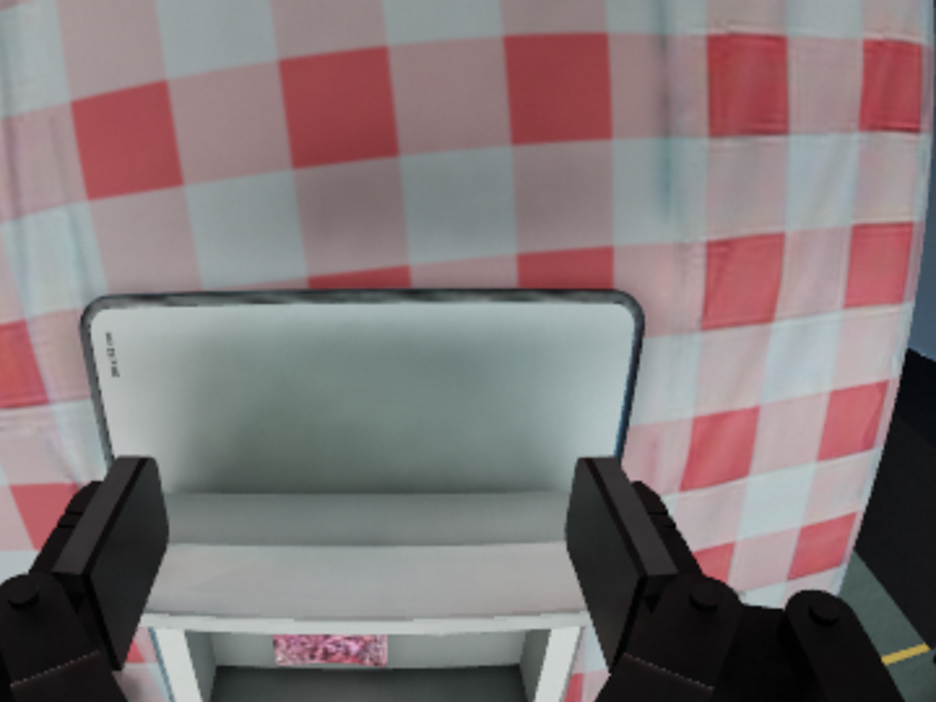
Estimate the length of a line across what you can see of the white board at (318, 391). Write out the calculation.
True size ~ 22.9 cm
Endpoints: (91, 391), (633, 391)
Size in the image = 633 - 91 = 542 px
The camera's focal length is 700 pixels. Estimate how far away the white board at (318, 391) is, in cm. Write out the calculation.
Distance from the camera = focal length * true size / size in the image = 700 * 22.9 / 542 = 29.6 cm
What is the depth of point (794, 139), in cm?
23.9
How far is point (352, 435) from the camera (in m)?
0.289
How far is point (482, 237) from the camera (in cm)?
25.8
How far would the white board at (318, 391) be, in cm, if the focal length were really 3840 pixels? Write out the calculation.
Distance from the camera = focal length * true size / size in the image = 3840 * 22.9 / 542 = 162.2 cm
